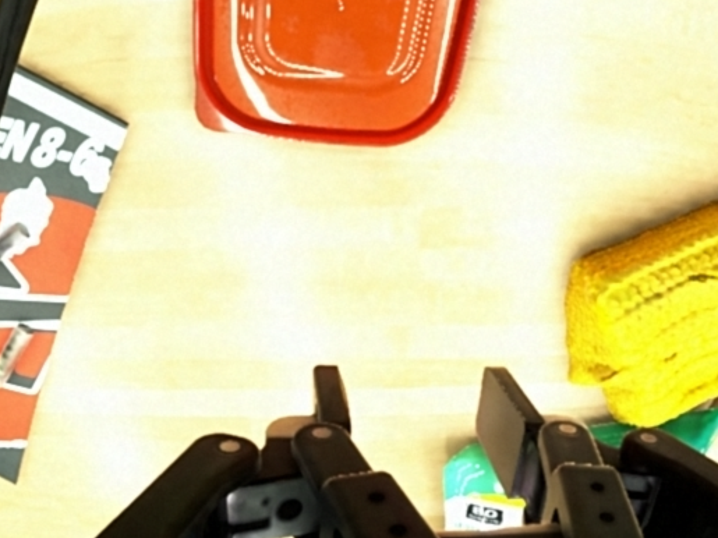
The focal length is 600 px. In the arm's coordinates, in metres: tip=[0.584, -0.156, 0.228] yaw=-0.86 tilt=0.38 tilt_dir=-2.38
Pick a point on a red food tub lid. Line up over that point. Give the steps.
Red food tub lid: at (321, 22)
Spot straight below the gripper: (358, 167)
Offset right in the picture ≈ -0.022 m
Offset up in the picture ≈ 0.074 m
Picture right, in the arm's axes = (cos(yaw), sin(yaw)) = (cos(-0.86), sin(-0.86)) = (0.652, -0.758)
Picture up, in the arm's axes = (-sin(yaw), cos(yaw)) = (0.758, 0.652)
Move = offset right × picture right + offset up × picture up = -0.022 × (0.652, -0.758) + 0.074 × (0.758, 0.652) = (0.042, 0.065) m
Goal = tip + move = (0.584, -0.156) + (0.042, 0.065) = (0.626, -0.091) m
Distance to move = √(0.042² + 0.065²) = 0.077 m
Already lined up (within 0.02 m)? 0.077 ≥ 0.02, so no
